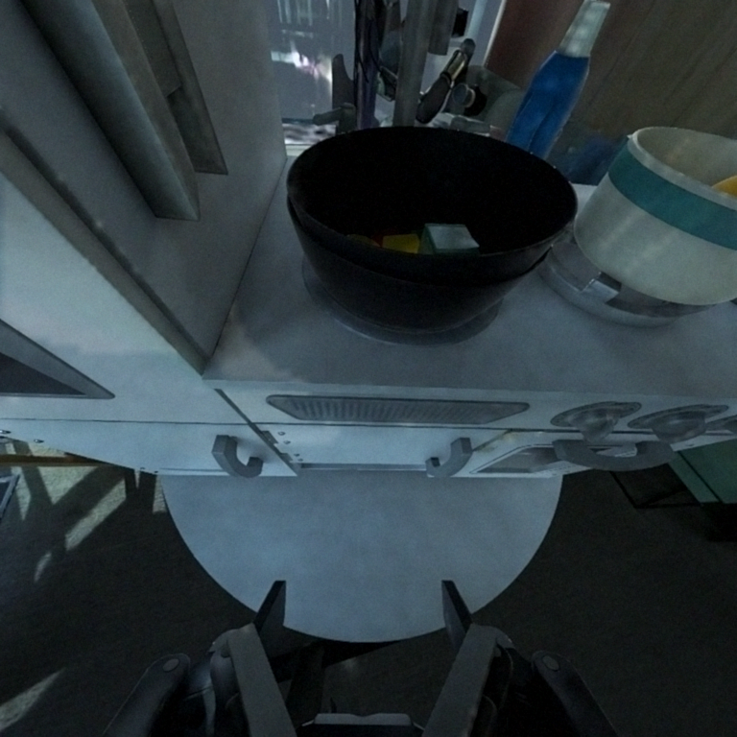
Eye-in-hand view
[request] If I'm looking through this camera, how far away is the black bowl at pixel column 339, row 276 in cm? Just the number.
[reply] 14.0
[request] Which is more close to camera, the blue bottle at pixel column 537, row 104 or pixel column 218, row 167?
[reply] pixel column 218, row 167
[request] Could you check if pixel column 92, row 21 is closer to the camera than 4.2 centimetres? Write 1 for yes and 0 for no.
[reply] 0
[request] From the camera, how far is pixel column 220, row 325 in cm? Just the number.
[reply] 16.1
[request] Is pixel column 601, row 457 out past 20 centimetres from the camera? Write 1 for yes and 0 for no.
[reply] 1
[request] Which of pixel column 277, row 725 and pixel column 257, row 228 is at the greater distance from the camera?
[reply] pixel column 257, row 228
